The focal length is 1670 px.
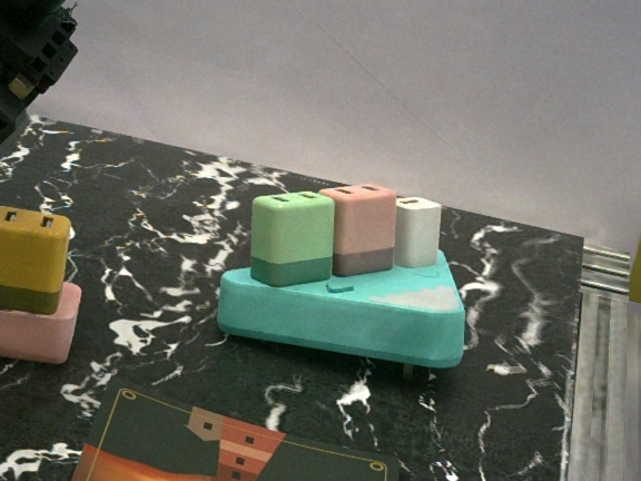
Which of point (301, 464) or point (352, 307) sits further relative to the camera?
point (352, 307)

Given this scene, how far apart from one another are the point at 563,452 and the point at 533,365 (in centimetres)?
9.5

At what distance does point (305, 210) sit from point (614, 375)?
0.22 metres

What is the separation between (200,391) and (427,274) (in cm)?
15.8

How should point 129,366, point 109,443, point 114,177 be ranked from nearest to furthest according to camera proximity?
point 109,443 → point 129,366 → point 114,177

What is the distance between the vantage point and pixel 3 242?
821mm

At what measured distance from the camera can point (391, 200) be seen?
36.38 inches

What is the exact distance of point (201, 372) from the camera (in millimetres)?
870

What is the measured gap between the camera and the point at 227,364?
883mm

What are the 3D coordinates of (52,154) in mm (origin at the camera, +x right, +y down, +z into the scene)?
(-179, -58, 1116)

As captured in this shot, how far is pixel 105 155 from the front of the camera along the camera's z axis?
1130 mm

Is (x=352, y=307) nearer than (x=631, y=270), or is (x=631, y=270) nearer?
(x=352, y=307)

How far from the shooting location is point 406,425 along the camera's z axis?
33.65 inches

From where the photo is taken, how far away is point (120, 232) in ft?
3.34

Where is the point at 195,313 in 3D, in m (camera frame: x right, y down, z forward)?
(-0.070, 0.041, 0.932)

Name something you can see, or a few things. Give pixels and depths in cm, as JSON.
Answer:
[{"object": "green plug", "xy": [306, 254], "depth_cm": 89.6}, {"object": "yellow plug", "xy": [28, 236], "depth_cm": 82.0}]

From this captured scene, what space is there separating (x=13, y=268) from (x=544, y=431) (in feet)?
0.94

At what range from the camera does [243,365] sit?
34.84 inches
